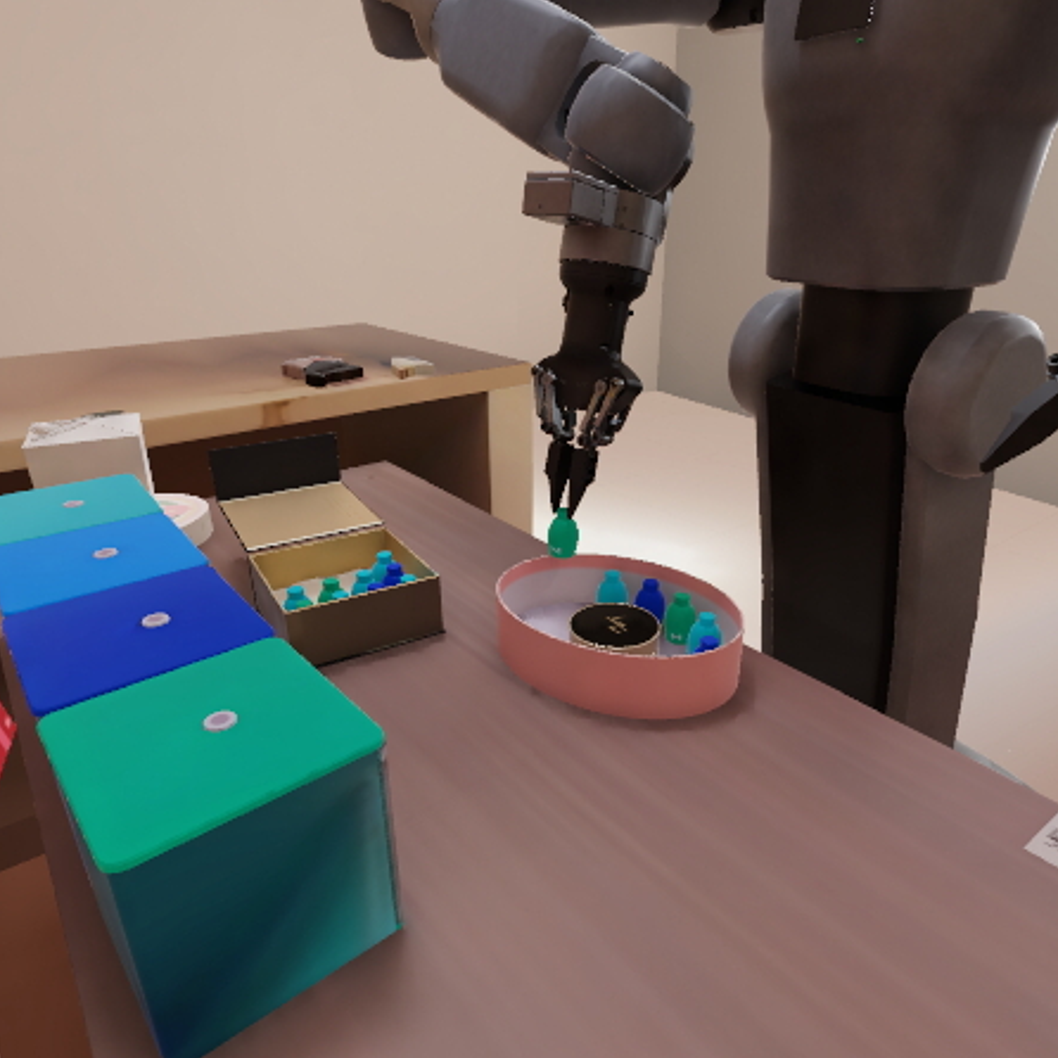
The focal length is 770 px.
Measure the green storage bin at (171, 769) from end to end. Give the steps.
Physical span ≈ 16.5 cm
Opposite edges: (187, 665), (301, 991)
Span in the image = √((301 − 187)² + (991 − 665)²) = 345 px
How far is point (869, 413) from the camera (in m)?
0.70
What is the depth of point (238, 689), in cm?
38.2
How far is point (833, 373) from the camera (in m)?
0.72
